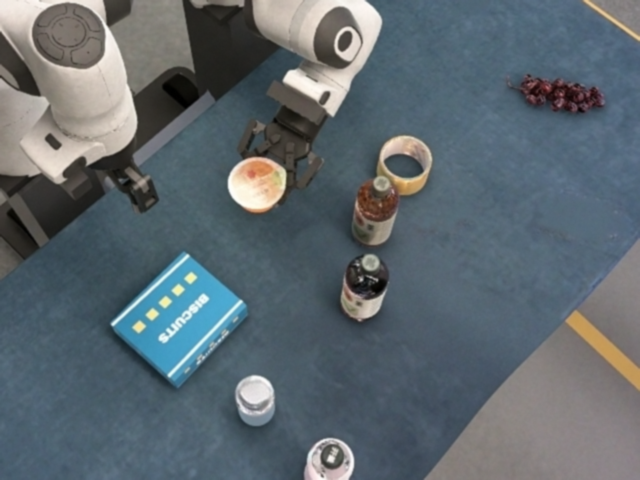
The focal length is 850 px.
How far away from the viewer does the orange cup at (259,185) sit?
1.33 metres
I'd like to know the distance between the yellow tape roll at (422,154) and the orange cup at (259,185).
0.31 metres
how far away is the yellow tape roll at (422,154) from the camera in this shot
1.47 metres
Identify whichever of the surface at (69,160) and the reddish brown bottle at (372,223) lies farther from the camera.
the reddish brown bottle at (372,223)
